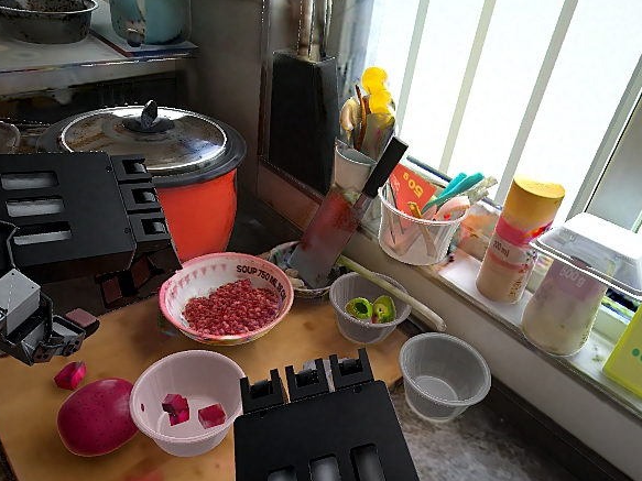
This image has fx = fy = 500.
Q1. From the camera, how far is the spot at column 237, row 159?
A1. 0.760 m

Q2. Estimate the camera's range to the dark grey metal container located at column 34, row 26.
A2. 0.845 m

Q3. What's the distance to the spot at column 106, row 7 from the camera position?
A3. 1.143 m

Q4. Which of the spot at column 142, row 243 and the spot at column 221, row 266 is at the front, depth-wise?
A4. the spot at column 142, row 243

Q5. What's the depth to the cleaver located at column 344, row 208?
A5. 0.782 m

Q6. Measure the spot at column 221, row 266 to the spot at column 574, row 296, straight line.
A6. 0.503 m

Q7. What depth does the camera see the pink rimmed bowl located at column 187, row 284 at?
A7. 0.762 m

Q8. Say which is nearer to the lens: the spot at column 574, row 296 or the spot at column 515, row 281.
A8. the spot at column 574, row 296

